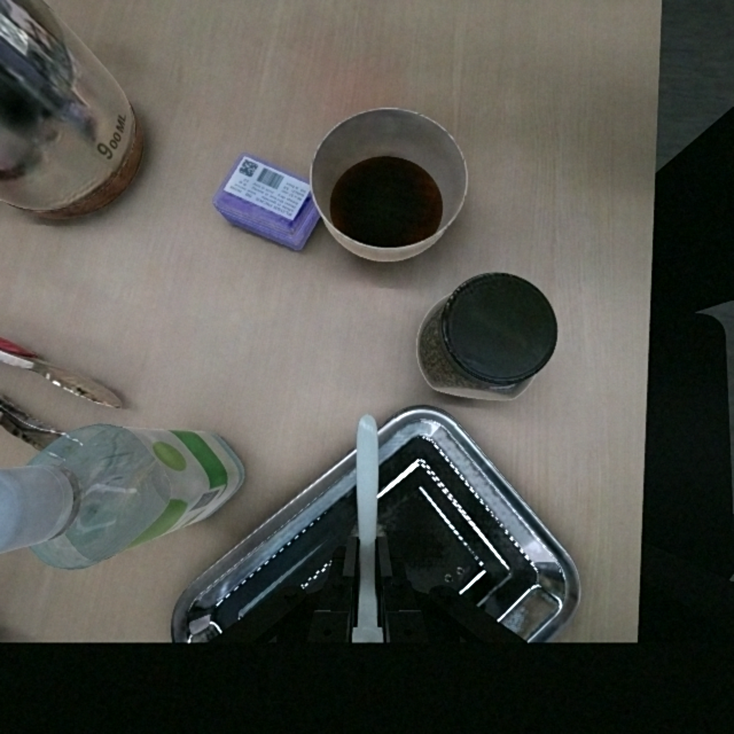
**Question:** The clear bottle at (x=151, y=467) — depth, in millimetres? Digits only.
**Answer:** 166

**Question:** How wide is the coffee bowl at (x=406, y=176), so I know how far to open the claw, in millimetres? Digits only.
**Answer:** 120

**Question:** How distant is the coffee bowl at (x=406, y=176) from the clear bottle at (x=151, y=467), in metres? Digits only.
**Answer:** 0.284

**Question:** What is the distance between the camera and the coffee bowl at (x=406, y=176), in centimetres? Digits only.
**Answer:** 27.9

